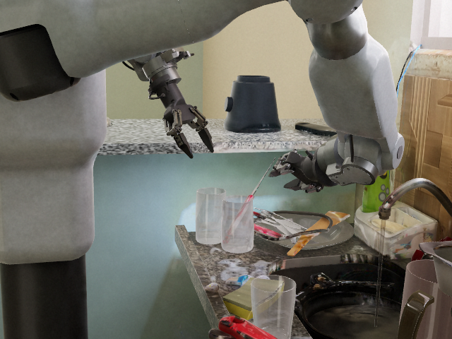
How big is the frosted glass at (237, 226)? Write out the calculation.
Actual size ≈ 13.1 cm
Opposite edges: (237, 194), (237, 253)
Size in the image = 253 - 194 = 59 px
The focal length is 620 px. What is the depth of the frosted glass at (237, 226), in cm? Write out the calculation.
Depth = focal length · actual size / size in the image = 620 · 13.1 / 59 = 137.7 cm
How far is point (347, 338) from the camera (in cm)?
109.9
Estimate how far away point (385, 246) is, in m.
1.32
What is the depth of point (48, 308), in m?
0.94
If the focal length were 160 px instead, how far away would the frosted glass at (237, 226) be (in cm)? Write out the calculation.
Depth = focal length · actual size / size in the image = 160 · 13.1 / 59 = 35.5 cm
